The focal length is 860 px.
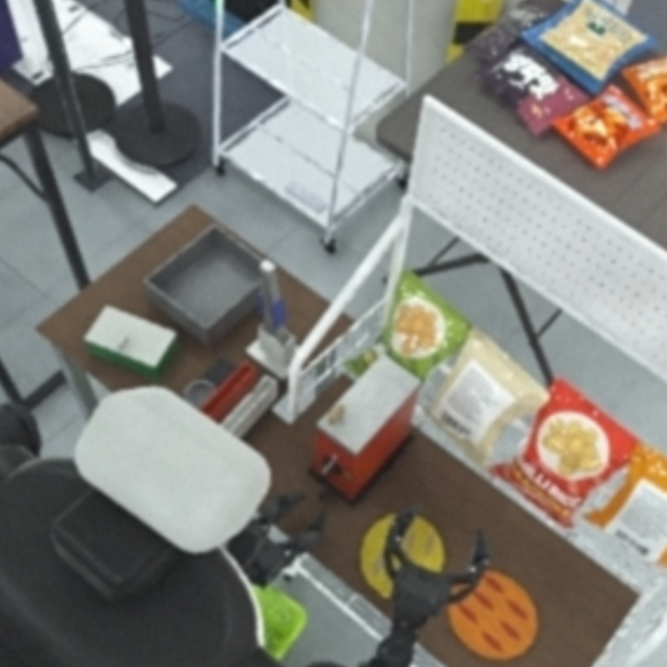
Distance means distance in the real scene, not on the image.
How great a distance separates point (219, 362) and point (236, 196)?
1.52 metres

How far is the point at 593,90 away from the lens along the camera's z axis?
7.194 ft

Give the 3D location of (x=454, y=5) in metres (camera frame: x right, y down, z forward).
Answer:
(0.336, -0.888, 2.464)

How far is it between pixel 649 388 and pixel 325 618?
1.23 m

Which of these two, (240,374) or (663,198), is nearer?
(240,374)

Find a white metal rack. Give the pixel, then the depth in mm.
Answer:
(348,165), 2948 mm

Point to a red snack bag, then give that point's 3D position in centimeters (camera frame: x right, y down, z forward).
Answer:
(567, 426), at (37.6, 15.0, 135.8)

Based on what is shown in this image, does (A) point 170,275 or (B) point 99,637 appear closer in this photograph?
(B) point 99,637

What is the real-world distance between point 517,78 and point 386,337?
38.37 inches

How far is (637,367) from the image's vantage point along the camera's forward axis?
266.9cm

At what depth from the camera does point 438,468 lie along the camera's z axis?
1.46 m

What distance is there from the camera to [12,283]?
2745 millimetres

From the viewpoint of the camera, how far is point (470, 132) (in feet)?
3.86

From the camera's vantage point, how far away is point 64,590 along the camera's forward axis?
0.76 m

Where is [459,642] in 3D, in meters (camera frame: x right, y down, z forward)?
(0.197, 0.483, 1.295)

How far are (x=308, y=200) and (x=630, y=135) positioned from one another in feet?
3.50

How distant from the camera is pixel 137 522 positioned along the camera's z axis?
0.74 meters

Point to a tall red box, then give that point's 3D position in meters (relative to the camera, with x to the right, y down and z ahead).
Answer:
(369, 440), at (0.056, 0.163, 1.284)

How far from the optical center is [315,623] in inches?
86.03

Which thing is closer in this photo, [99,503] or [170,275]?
[99,503]
